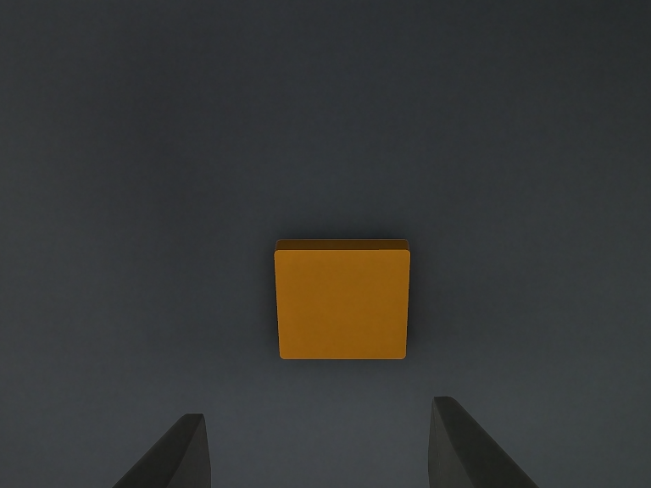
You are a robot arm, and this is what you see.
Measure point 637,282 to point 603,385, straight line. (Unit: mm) 25 mm
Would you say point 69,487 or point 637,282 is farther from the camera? Point 69,487
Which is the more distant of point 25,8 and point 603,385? Point 603,385
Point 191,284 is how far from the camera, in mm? 143 mm
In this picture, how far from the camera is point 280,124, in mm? 127 mm
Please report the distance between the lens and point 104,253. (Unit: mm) 140 mm
